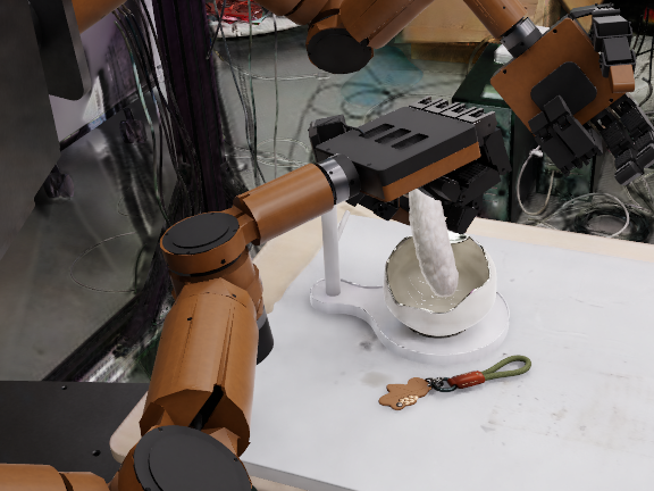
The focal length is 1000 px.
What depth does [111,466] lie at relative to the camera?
139.8cm

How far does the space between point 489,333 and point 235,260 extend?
41.3cm

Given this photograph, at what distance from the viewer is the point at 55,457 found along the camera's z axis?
1419 mm

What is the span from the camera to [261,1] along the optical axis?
4.655 ft

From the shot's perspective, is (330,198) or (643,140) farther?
(643,140)

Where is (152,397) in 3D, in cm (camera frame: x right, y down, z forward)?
(-13.5, 11.7, 77.6)

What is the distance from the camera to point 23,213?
110.4 centimetres

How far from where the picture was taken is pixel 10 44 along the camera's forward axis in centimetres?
106.9

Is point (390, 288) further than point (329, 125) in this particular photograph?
Yes

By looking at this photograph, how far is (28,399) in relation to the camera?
5.007ft

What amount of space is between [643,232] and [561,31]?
4.594ft

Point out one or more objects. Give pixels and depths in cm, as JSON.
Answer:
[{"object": "white stand", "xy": [330, 300], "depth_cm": 128.4}, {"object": "keychain", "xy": [469, 379], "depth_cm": 114.7}, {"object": "white furry round pouch", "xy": [444, 271], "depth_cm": 109.9}]

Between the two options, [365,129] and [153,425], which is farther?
[365,129]

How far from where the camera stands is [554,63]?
4.062 ft

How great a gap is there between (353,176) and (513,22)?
0.39 m

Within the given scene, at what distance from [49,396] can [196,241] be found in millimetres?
731

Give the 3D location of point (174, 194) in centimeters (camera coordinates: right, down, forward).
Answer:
(-35.1, -11.6, 231.0)

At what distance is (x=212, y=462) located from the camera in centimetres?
74.5
